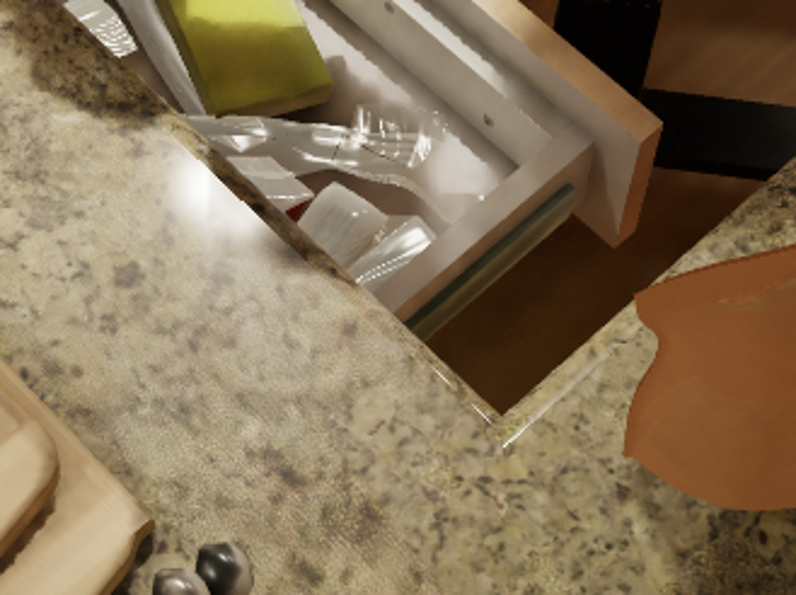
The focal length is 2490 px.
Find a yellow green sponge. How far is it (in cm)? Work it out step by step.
Position in the image: (233, 30)
Edge pixels: (179, 54), (295, 1)
Span in pixels = sqrt((295 - 179)^2 + (54 - 1)^2) = 128 px
True span ≈ 7.4 cm
Distance from the camera = focal length * true span / span in pixels = 2490 * 7.4 / 128 = 144.0 cm
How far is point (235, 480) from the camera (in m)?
1.162
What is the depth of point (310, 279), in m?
1.214
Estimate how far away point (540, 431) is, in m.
1.170
